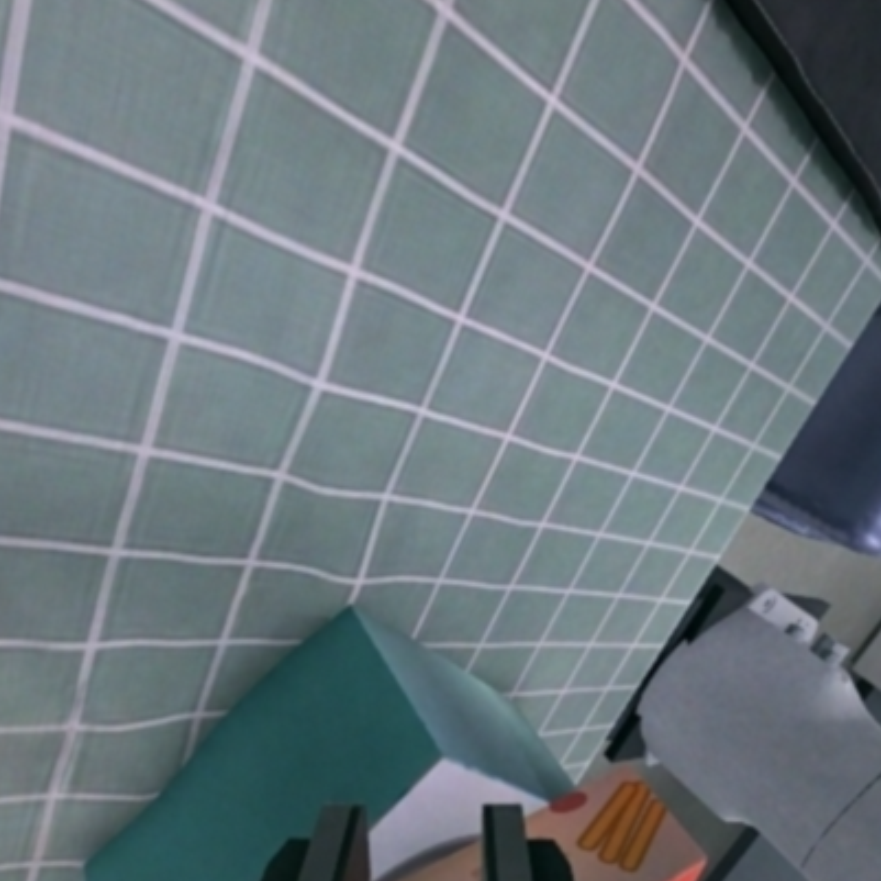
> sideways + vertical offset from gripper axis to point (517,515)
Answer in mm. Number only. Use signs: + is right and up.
31, -11
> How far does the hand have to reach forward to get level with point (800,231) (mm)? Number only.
262
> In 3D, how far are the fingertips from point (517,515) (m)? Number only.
0.214
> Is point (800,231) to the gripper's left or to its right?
right
